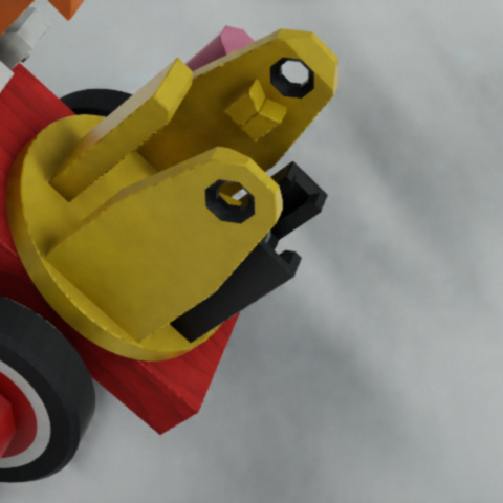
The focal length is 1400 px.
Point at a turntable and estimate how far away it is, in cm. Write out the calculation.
Pixel: (175, 236)
Endpoints: (141, 87), (254, 302)
Apparent size = √((254 − 141)² + (302 − 87)²) = 243 px
Real size ≈ 5.1 cm
Distance from the camera = focal length × real size ÷ apparent size = 1400 × 5.1 ÷ 243 = 29.4 cm
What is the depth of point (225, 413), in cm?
38.3
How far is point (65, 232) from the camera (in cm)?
30.0
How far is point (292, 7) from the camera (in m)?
0.504
